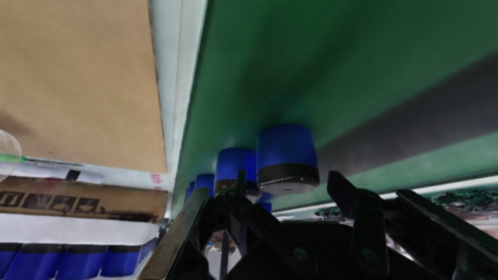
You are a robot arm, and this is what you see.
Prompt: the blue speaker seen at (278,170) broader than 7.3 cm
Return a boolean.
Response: false

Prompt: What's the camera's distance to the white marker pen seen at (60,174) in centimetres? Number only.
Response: 25.4

